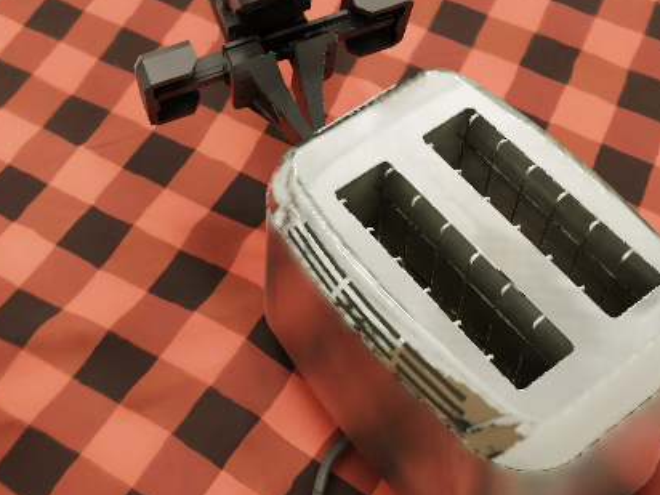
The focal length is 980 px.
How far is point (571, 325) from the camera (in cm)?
44.7
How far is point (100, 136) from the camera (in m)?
0.77
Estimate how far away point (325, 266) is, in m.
0.48
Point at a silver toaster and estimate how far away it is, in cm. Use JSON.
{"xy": [534, 329], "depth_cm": 47.1}
